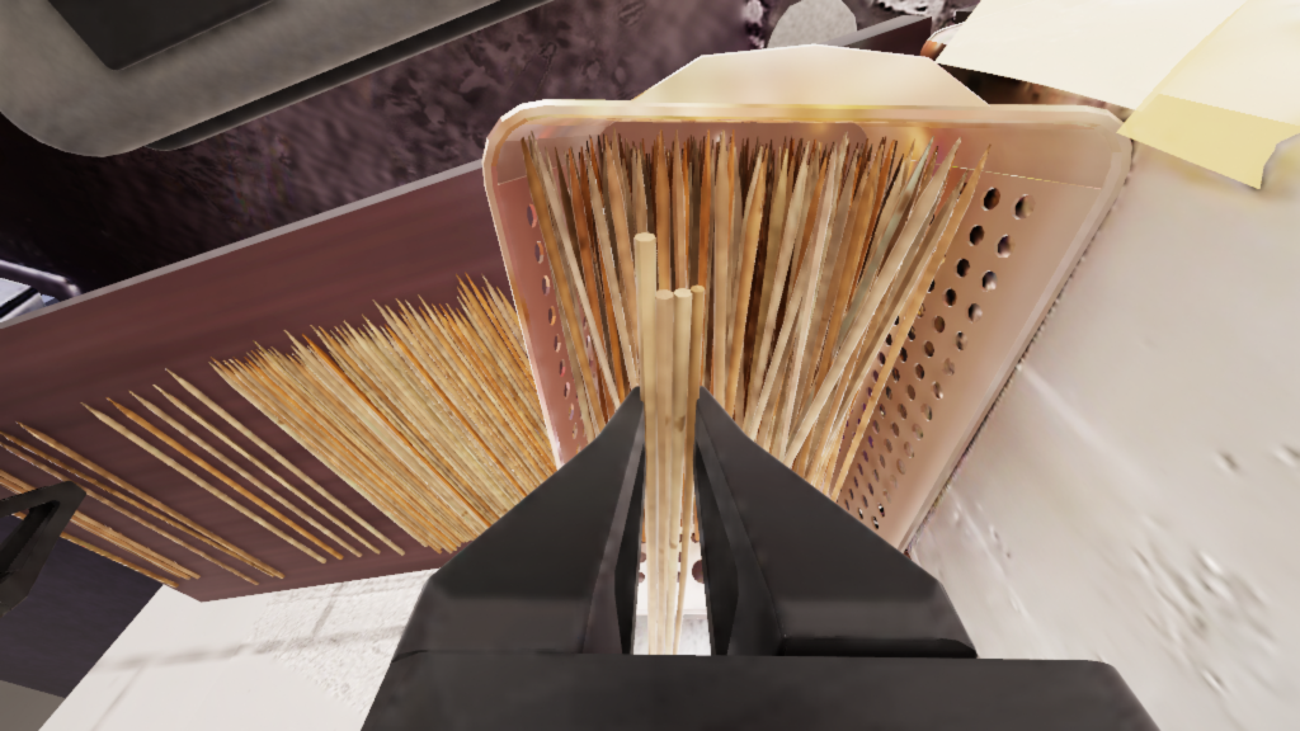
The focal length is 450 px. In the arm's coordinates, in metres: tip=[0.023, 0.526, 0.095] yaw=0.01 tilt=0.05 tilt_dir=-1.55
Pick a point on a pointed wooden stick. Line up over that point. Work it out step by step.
Pointed wooden stick: at (612, 188)
Spot straight below the gripper: (667, 318)
Error right in the image ≈ -0.016 m
Error up in the image ≈ 0.046 m
Image right, in the arm's axes = (cos(yaw), sin(yaw)) = (cos(0.01), sin(0.01)) = (1.000, 0.010)
Image up, in the arm's axes = (-sin(yaw), cos(yaw)) = (-0.010, 1.000)
Move = error right · image right + error up · image up = -0.016 · (1.000, 0.010) + 0.046 · (-0.010, 1.000) = (-0.016, 0.046) m
New position = tip + move = (0.023, 0.526) + (-0.016, 0.046) = (0.007, 0.572) m
Distance to move = √((-0.016)² + 0.046²) = 0.049 m
Lined up already (within 0.02 m)? 0.049 ≥ 0.02, so no
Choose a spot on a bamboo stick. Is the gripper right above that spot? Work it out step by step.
Bamboo stick: at (489, 509)
Spot straight below the gripper: (667, 318)
Error right in the image ≈ -0.144 m
Error up in the image ≈ -0.237 m
Image right, in the arm's axes = (cos(yaw), sin(yaw)) = (cos(0.01), sin(0.01)) = (1.000, 0.010)
Image up, in the arm's axes = (-sin(yaw), cos(yaw)) = (-0.010, 1.000)
Move = error right · image right + error up · image up = -0.144 · (1.000, 0.010) + (-0.237) · (-0.010, 1.000) = (-0.142, -0.238) m
New position = tip + move = (0.023, 0.526) + (-0.142, -0.238) = (-0.119, 0.288) m
Distance to move = √((-0.142)² + (-0.238)²) = 0.277 m
Lined up (within 0.02 m)? 0.277 ≥ 0.02, so no
